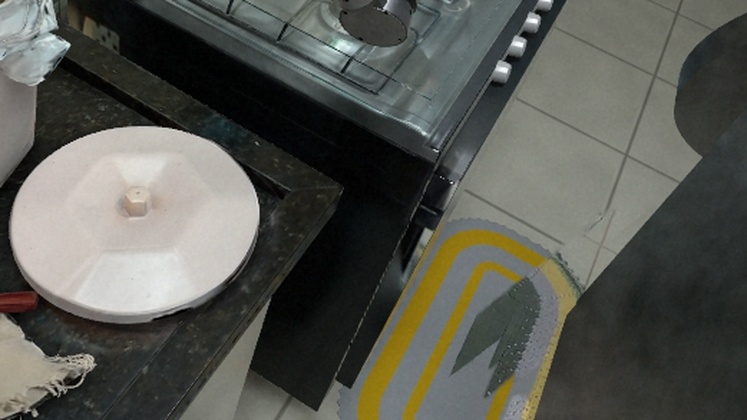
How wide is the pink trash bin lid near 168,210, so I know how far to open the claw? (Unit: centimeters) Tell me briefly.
Looks like 22.0 centimetres.
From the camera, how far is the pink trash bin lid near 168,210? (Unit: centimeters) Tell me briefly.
69.8 centimetres.
